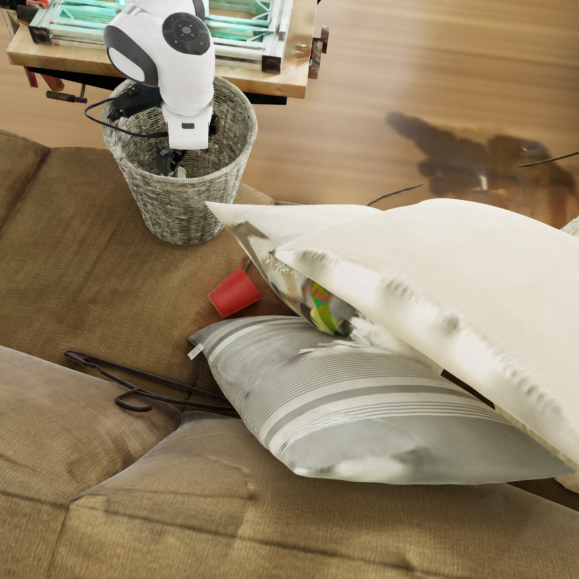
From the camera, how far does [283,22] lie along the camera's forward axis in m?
1.242

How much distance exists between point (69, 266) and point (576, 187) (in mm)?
1753

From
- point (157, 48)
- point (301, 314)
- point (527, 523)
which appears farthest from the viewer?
point (301, 314)

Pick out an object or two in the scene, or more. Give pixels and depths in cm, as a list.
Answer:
- grey striped pillow (353, 413): 64.0 cm
- clothes hanger (137, 391): 97.0 cm
- cream pillow (478, 282): 64.8 cm

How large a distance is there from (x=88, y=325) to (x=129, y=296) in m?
0.096

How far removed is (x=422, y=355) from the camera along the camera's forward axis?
0.846 metres

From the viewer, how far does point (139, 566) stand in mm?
566

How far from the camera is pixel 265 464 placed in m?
0.692

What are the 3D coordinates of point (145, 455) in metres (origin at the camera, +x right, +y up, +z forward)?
(-0.185, -0.214, 0.761)

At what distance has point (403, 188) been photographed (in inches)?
81.01

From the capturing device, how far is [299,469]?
1.783ft

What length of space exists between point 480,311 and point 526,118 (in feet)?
6.418

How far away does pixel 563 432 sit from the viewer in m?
0.553

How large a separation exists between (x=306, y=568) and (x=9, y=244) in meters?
0.998

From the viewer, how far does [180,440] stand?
805 millimetres

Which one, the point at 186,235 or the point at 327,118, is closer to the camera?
the point at 186,235

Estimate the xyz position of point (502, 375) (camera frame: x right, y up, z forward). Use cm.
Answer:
(21.3, -8.5, 59.2)

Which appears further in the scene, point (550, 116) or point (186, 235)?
point (550, 116)
